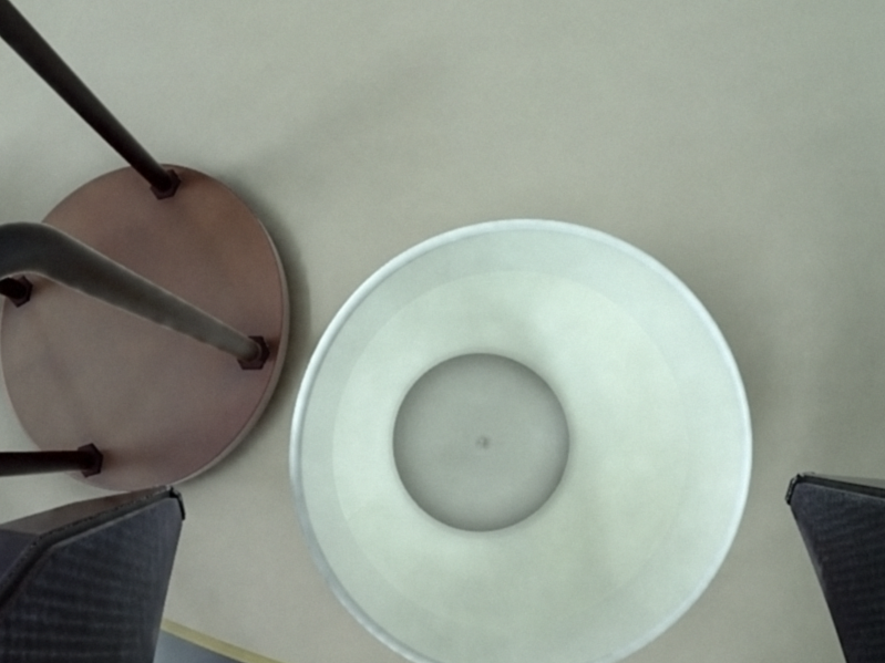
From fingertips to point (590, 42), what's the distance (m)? 0.183 m
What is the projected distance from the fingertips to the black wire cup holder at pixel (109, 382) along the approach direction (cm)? 8.8 cm
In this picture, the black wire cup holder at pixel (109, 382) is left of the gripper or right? left
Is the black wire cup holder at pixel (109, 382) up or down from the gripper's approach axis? down
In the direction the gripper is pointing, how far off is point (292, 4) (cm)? 15.9 cm
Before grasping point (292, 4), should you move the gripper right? no
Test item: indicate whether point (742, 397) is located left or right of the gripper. right
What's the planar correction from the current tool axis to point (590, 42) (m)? right: 0.054 m, then up: 0.091 m
